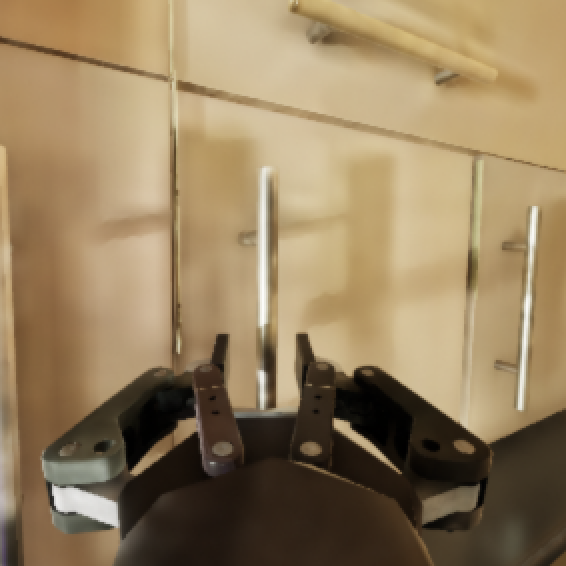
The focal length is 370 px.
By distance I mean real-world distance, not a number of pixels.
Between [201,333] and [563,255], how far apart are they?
0.459 m

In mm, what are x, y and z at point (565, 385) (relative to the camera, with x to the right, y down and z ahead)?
(354, 129, 503)

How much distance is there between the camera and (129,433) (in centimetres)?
13.4

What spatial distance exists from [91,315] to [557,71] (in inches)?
20.62

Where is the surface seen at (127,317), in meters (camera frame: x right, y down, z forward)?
(-0.086, 0.018, 0.190)

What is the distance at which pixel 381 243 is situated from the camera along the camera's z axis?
30.0 centimetres

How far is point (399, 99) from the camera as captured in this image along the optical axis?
289 millimetres

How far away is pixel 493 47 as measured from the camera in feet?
1.148

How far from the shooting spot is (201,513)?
68 millimetres

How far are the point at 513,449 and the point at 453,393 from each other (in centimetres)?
12.3

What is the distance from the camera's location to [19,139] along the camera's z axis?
0.155 meters

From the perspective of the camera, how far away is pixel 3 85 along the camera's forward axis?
150mm

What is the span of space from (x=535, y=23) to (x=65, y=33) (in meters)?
0.444

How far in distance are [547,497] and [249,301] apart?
1.079 feet

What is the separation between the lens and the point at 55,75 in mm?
160

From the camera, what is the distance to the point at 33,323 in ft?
0.544

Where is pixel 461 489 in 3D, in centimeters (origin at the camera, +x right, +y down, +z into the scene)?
(5.1, 6.1, 11.5)

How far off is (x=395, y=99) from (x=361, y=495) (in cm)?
28.8
